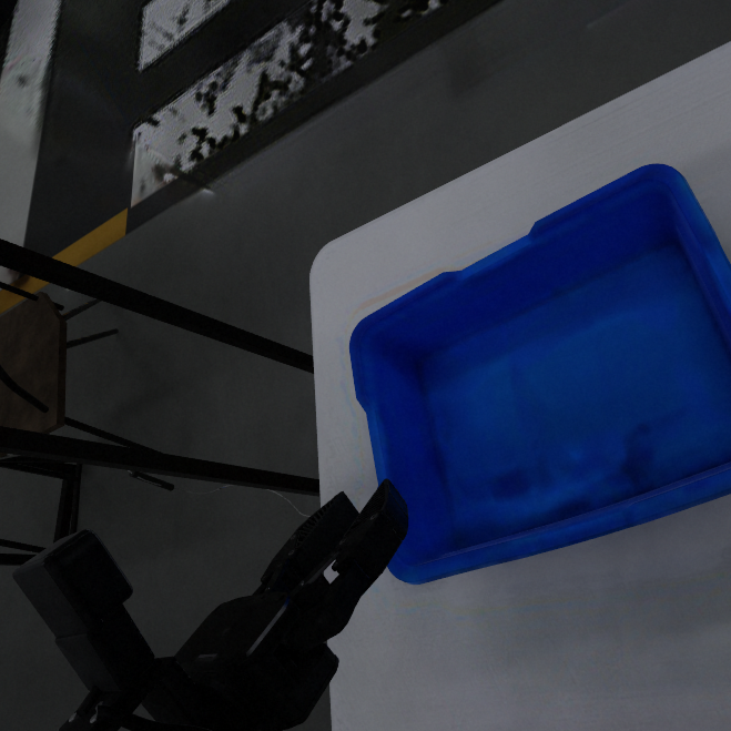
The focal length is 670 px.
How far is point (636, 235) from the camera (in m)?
0.550
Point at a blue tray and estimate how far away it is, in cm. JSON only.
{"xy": [487, 384], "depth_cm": 61.5}
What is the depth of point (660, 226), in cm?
54.4
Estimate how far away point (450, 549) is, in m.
0.566
